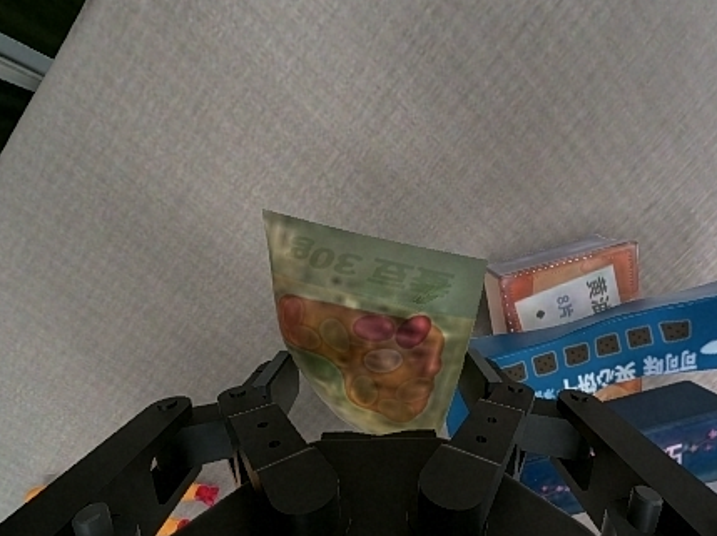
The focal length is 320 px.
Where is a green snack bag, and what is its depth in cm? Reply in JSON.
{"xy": [396, 314], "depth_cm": 12.5}
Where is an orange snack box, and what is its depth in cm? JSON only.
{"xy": [515, 296], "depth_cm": 21.3}
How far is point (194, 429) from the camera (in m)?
0.095
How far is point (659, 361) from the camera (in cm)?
19.1
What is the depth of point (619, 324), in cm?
18.5
